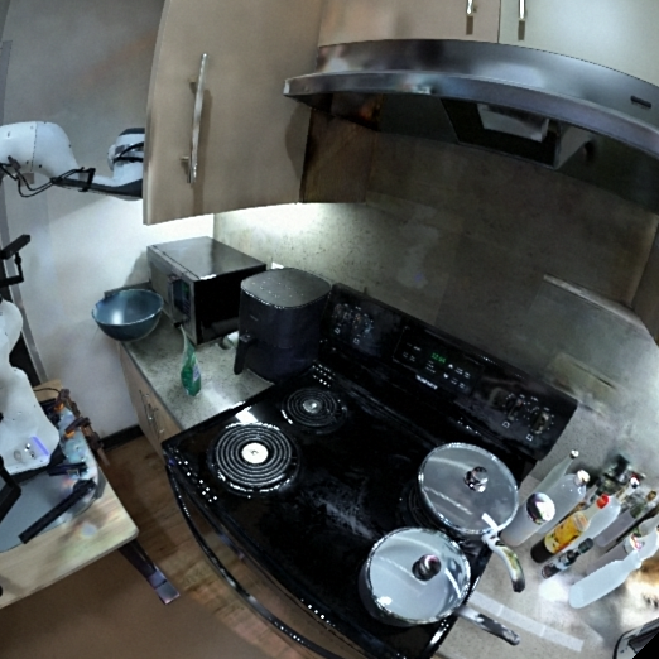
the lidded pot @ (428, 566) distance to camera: 40.6 cm
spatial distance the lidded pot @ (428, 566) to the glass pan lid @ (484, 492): 26.4 cm
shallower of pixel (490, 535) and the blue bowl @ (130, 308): pixel (490, 535)
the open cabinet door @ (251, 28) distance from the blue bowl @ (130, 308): 116.8 cm
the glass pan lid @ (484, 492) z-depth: 59.7 cm
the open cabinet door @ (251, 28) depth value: 37.1 cm
